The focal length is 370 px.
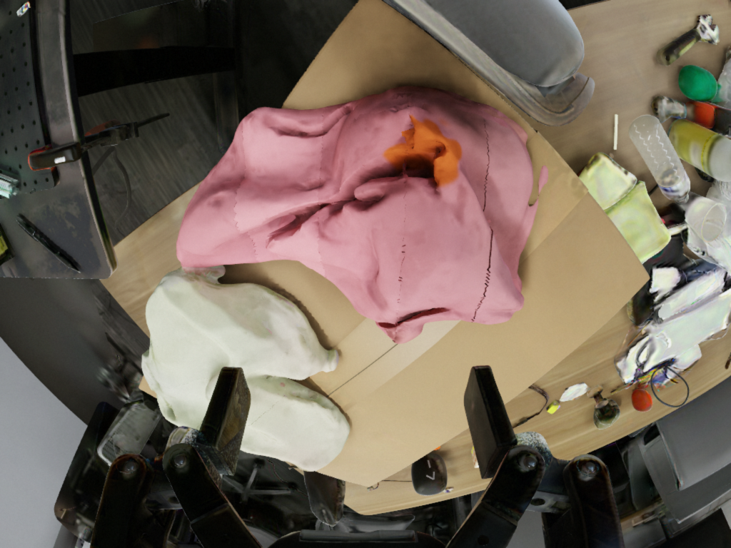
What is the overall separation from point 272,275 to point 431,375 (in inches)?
7.13

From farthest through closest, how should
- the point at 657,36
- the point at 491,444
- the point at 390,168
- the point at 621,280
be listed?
the point at 657,36
the point at 621,280
the point at 390,168
the point at 491,444

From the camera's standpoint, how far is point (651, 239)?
44.2 centimetres

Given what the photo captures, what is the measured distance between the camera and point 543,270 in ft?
0.929

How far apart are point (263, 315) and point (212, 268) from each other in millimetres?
55

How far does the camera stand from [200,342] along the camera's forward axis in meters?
0.275

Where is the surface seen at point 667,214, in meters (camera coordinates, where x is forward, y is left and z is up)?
(0.497, -0.536, 0.106)

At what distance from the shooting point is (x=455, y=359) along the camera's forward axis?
0.337m

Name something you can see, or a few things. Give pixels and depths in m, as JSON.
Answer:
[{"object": "pink cloth", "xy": [456, 203], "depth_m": 0.185}, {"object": "adjustable wrench", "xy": [695, 35], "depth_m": 0.330}, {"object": "crumpled cloth", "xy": [208, 339], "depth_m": 0.272}, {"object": "translucent cup", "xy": [697, 215], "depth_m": 0.450}, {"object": "clear plastic bottle", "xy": [652, 135], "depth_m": 0.393}]

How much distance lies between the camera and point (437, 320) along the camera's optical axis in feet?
0.884

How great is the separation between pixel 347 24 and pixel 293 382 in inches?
12.32

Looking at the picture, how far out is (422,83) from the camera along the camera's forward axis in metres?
0.211

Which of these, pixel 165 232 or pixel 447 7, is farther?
pixel 165 232

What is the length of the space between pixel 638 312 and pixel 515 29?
72.1 cm

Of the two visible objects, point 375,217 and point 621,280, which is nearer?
point 375,217

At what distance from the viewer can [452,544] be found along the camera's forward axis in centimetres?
6.8

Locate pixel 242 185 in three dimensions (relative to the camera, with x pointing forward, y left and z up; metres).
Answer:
(0.221, 0.078, 0.056)

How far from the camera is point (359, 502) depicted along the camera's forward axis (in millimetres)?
1092
